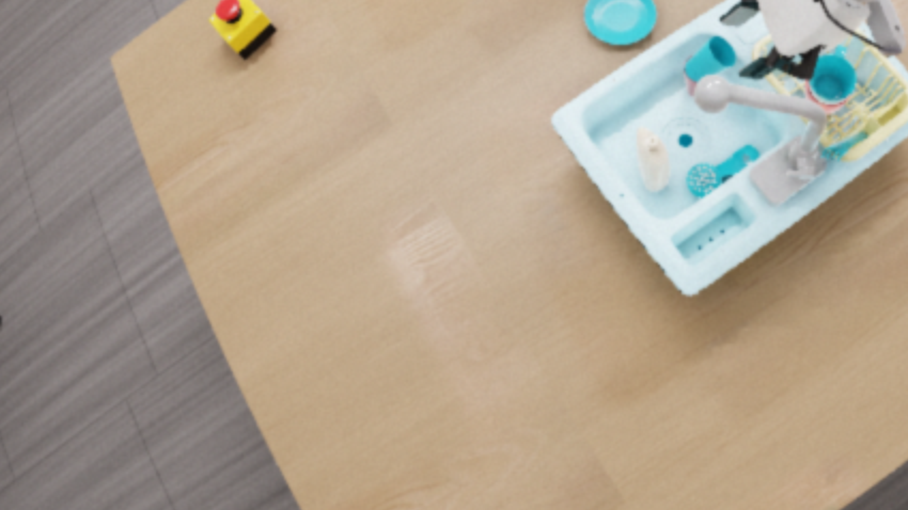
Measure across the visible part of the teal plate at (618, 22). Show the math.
Actual size ~ 9.9 cm
Edge pixels: (583, 14), (655, 14)
Apparent size = 655 - 583 = 72 px
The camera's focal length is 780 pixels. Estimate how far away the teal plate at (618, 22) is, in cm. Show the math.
Depth = focal length * actual size / apparent size = 780 * 9.9 / 72 = 107.2 cm
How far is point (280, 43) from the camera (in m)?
1.08
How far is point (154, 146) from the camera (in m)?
1.06
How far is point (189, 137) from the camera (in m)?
1.06
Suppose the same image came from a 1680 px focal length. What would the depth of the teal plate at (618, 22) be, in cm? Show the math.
Depth = focal length * actual size / apparent size = 1680 * 9.9 / 72 = 231.0 cm
